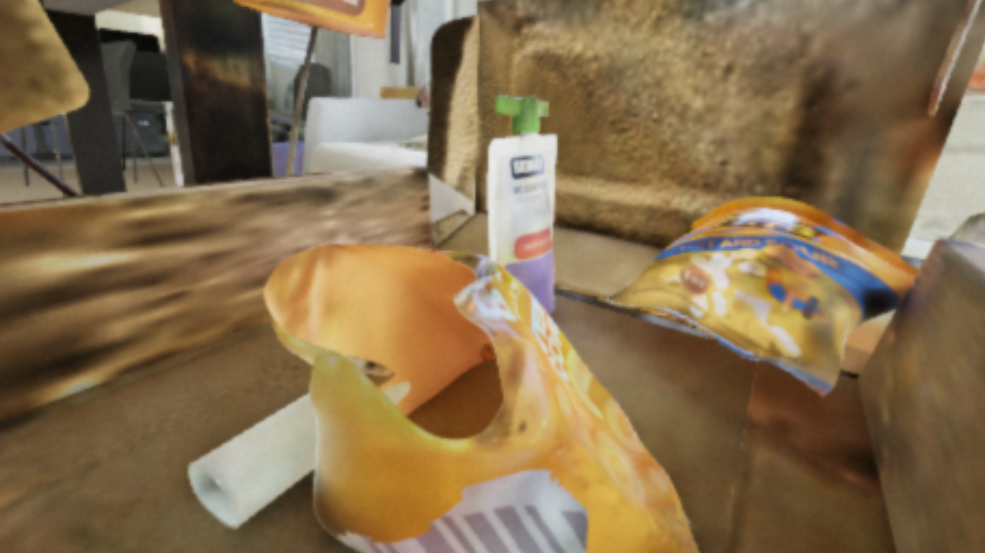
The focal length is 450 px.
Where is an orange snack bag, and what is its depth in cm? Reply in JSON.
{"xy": [618, 534], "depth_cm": 11.2}
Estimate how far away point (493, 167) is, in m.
0.24
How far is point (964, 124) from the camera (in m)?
0.93
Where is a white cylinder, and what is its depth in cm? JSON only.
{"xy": [268, 465], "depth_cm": 13.6}
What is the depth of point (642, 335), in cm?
26.1
